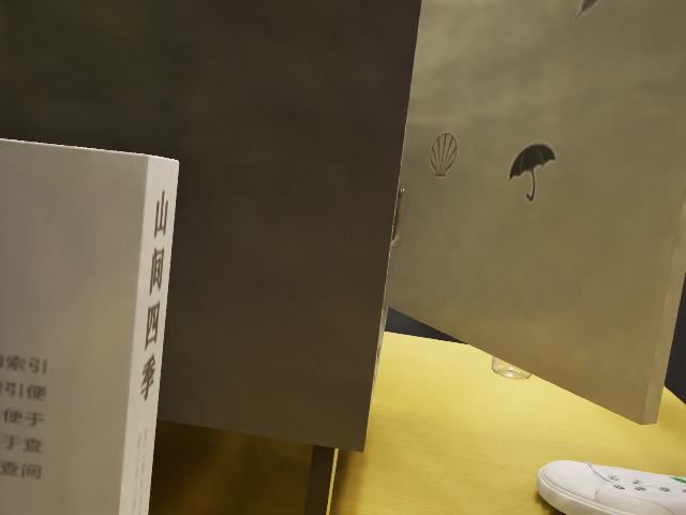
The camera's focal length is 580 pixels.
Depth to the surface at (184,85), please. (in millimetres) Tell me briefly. The depth is 306 millimetres.
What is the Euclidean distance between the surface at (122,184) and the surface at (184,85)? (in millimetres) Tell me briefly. My estimate is 107 millimetres.
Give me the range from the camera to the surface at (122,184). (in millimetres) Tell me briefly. The camera is 220 millimetres from the surface at (122,184).
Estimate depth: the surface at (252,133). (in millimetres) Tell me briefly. Close to 305 millimetres.
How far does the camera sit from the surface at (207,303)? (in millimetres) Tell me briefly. Estimated at 318 millimetres.
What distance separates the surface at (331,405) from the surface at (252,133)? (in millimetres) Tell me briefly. 152 millimetres
